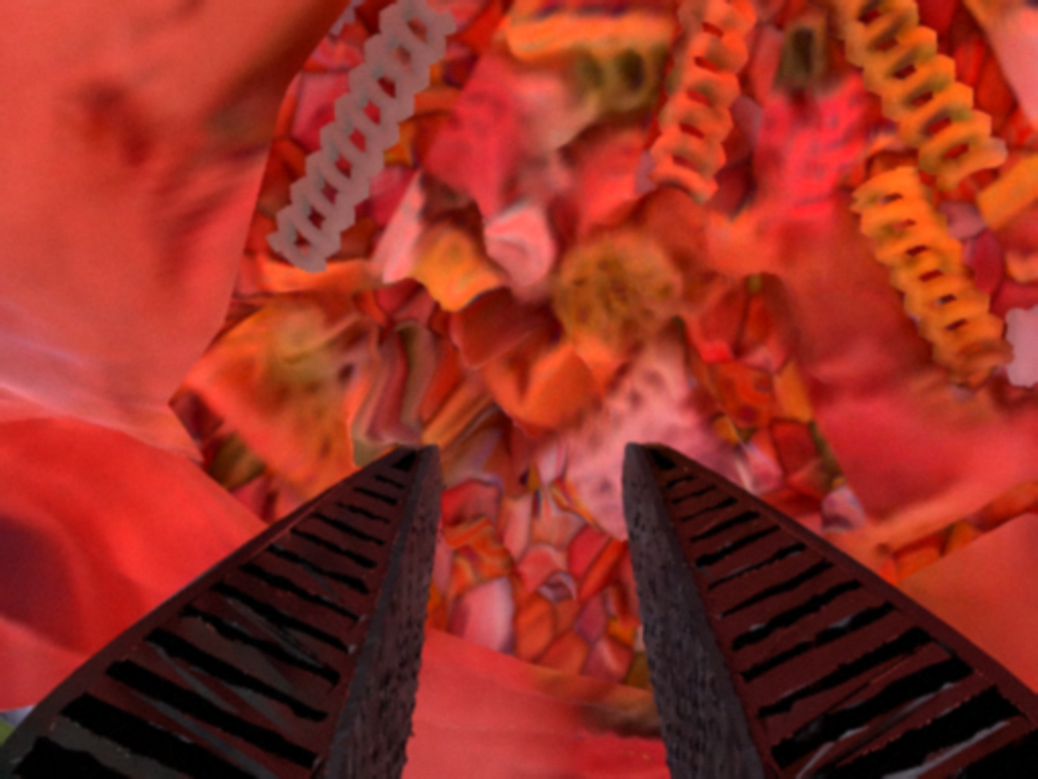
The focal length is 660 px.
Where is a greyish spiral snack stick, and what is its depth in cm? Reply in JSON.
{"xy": [284, 234], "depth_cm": 12.9}
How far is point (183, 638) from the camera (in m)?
0.059
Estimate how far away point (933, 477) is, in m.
0.142
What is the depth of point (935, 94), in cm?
12.6
